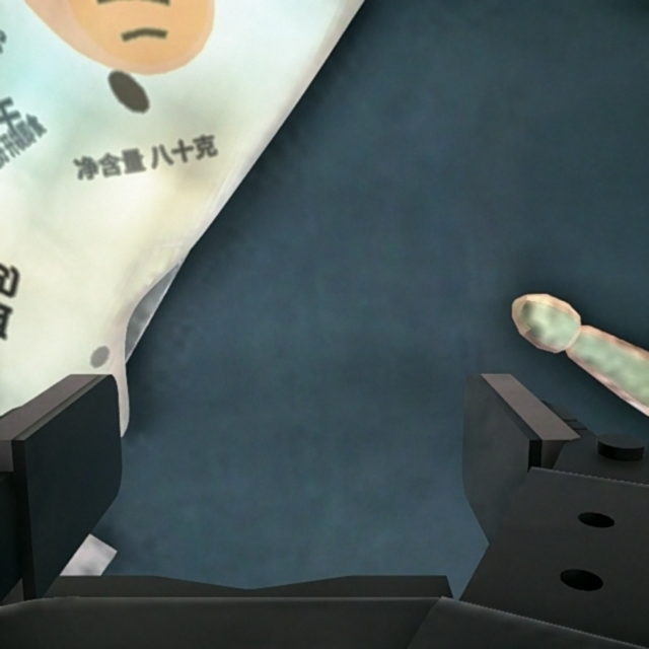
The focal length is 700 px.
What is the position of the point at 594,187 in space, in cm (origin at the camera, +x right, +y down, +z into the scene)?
(7.3, -3.7, 18.8)

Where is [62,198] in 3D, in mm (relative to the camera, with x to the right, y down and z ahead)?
(-62, -30, 165)

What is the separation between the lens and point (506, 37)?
184 mm

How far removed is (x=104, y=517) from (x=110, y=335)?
66mm

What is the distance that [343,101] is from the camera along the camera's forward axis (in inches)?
7.43

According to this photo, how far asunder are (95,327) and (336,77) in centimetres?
9.1

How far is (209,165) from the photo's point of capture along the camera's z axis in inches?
6.57

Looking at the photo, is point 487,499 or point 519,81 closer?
point 487,499

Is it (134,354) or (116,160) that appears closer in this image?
(116,160)

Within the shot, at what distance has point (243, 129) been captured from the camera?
0.548 ft

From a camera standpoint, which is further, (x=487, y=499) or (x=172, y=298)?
(x=172, y=298)

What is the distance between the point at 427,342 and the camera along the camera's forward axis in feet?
0.65

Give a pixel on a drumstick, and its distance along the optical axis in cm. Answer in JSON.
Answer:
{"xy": [537, 316], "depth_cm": 17.9}

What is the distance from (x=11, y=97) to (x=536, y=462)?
143 millimetres

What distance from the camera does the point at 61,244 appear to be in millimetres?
167

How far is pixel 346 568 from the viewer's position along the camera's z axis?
209 millimetres

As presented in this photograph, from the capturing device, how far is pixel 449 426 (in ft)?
0.66

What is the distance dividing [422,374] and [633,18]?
0.11 meters
